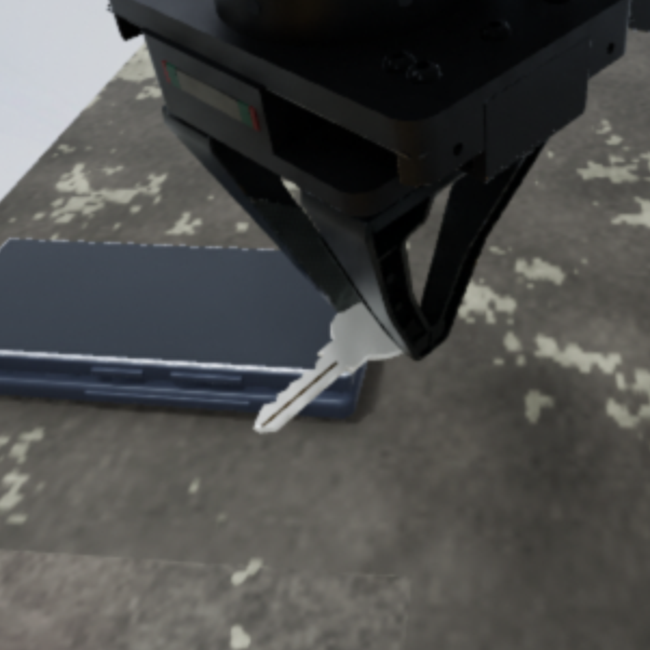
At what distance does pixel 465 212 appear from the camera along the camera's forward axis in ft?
0.686

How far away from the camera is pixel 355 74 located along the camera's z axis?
0.147 metres

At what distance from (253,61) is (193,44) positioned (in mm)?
22

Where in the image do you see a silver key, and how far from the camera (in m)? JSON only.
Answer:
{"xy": [337, 357], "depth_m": 0.231}

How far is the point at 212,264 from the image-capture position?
350 millimetres

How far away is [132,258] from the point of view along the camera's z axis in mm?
359

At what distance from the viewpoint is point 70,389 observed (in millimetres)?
316

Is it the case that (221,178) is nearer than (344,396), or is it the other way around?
(221,178)

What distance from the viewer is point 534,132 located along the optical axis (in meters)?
0.154

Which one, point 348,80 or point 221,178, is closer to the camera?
point 348,80

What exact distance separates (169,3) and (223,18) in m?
0.018

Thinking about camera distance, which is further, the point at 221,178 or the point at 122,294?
the point at 122,294

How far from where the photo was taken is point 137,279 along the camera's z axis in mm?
347

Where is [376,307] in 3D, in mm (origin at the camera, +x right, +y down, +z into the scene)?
(13, -4, 205)

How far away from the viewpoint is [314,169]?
0.537ft

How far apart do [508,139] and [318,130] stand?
43 mm

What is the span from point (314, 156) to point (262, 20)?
2.7cm

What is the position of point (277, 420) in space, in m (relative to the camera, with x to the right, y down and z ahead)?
(-0.012, 0.024, 0.214)
